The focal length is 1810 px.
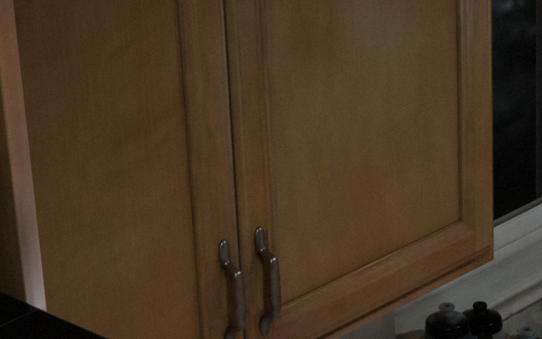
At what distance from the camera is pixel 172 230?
185.7 cm

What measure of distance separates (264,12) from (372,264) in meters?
0.371

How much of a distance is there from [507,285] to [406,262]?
0.744 m

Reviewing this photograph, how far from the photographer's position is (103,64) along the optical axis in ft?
5.711

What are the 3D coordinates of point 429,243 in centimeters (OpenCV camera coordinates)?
(19.0, 8.8, 216.4)

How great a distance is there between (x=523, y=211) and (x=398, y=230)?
0.892m

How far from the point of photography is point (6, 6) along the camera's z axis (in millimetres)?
1277

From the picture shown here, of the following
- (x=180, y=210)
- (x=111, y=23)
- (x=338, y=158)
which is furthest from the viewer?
(x=338, y=158)

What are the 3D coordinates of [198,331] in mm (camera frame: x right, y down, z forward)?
(-77, 171, 1919)

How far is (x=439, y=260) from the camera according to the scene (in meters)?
2.180

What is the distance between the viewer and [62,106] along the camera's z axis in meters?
1.715

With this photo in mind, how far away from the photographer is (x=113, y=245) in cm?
180.3

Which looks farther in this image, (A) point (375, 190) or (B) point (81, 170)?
(A) point (375, 190)

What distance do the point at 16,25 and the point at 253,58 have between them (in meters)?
0.305

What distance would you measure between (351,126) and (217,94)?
0.750 feet

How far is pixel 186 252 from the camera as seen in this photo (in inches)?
73.97

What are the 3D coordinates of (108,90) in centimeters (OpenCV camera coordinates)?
(-15.7, -7.6, 175.3)

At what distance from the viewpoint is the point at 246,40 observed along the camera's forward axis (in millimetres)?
1860

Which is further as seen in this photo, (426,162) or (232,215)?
(426,162)

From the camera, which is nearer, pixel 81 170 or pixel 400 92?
pixel 81 170

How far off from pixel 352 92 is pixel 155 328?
355mm

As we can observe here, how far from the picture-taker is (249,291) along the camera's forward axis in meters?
1.950

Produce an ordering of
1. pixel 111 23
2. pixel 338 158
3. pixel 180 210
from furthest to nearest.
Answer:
pixel 338 158 > pixel 180 210 > pixel 111 23
